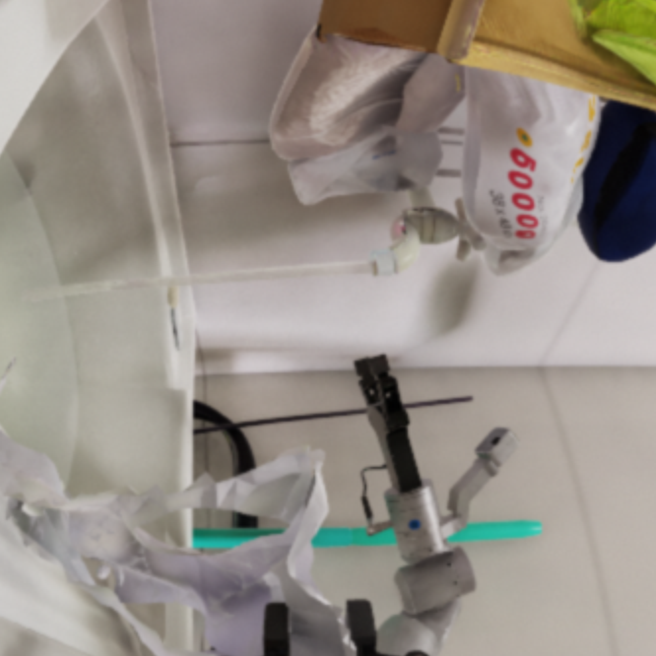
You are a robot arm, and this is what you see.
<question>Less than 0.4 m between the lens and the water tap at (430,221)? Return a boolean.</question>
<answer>False</answer>
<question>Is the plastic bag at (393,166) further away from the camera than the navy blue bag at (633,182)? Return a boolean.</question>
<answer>True</answer>
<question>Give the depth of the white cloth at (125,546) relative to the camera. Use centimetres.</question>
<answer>Maybe 22 cm.</answer>
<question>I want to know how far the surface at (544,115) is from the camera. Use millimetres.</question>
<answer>374 mm from the camera.</answer>
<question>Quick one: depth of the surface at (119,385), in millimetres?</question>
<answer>Close to 616 mm.</answer>
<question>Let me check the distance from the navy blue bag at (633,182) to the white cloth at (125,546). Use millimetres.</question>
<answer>Just about 456 mm.</answer>
